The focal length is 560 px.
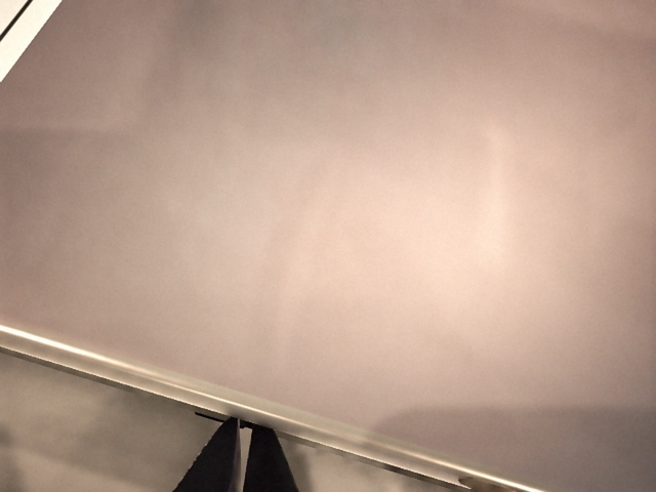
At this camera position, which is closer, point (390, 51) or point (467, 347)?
point (467, 347)

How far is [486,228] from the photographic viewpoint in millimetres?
111

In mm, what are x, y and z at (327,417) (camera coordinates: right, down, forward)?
(0, 29, 93)

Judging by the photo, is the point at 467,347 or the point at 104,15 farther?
the point at 104,15

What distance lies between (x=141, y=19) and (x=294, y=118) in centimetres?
4.4

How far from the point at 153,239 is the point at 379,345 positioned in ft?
0.151

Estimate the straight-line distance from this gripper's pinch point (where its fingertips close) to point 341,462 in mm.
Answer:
23

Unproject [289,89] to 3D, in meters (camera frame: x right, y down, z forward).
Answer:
(-0.008, -0.034, 0.123)

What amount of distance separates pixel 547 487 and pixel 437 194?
2.22 inches

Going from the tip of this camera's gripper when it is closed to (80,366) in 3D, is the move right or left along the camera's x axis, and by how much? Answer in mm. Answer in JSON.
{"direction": "left", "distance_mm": 27}

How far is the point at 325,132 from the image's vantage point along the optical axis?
11.8 centimetres

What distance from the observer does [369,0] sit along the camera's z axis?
0.448 ft

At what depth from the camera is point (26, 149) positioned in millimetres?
111

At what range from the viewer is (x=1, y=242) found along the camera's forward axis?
102 millimetres

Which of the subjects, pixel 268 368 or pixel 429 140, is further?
pixel 429 140

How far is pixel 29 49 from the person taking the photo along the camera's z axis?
122mm

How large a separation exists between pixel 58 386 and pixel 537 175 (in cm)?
10.9

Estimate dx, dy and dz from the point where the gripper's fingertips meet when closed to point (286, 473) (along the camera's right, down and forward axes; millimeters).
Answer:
(9, -2, -16)

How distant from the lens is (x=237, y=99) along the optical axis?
0.394 feet

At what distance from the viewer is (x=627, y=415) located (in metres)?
0.097

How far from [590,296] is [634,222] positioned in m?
0.021

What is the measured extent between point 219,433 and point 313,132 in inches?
2.44

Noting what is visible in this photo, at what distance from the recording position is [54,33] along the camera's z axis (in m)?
0.124

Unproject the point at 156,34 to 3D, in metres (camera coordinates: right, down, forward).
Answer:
(-0.039, -0.048, 0.126)
